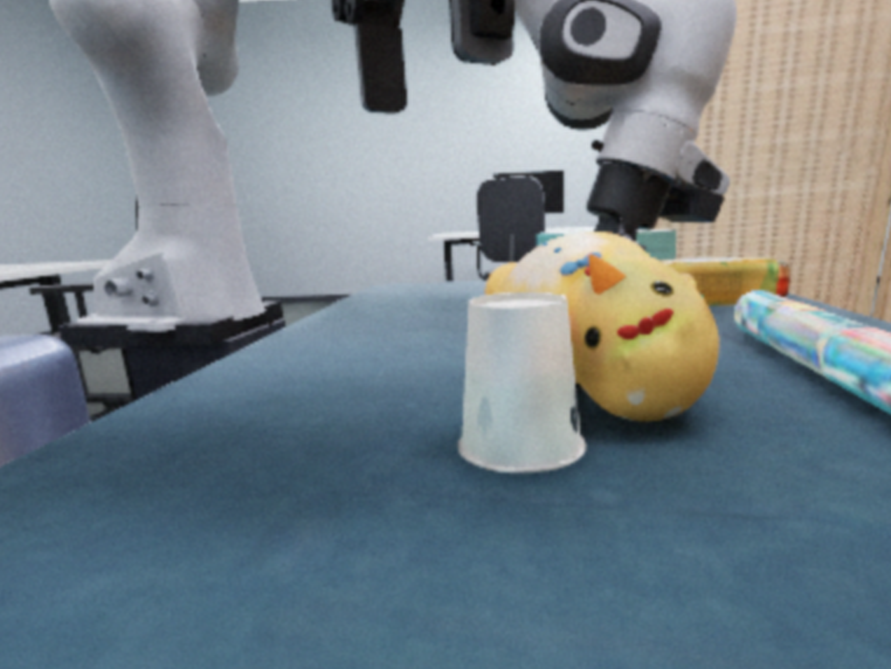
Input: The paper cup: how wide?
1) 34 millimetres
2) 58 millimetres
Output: 2
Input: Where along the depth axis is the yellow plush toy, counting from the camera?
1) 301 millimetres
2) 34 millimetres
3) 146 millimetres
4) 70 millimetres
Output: 1
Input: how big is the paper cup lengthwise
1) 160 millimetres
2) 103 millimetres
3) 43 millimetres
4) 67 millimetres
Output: 2
